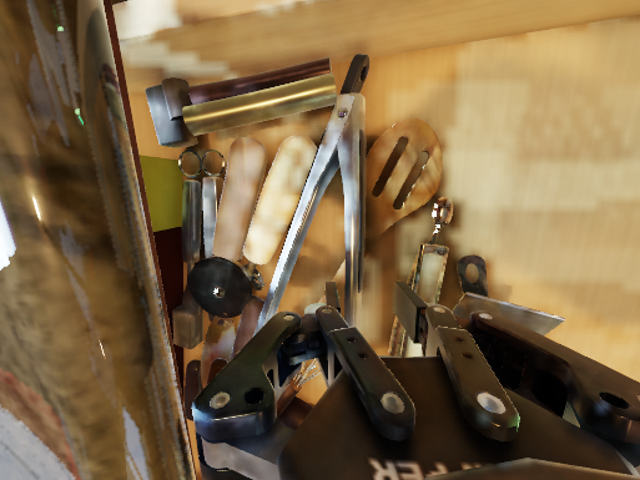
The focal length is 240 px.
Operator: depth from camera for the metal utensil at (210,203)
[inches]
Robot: Approximately 8.1 in.
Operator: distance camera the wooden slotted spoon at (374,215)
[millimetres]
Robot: It's roughly 184 mm from the lens.
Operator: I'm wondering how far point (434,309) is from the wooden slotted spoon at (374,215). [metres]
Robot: They're about 0.085 m apart.
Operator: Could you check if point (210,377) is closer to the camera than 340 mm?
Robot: yes
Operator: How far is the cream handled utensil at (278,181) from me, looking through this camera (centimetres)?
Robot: The cream handled utensil at (278,181) sits about 18.6 cm away.
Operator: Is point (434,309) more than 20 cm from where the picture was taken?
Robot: no
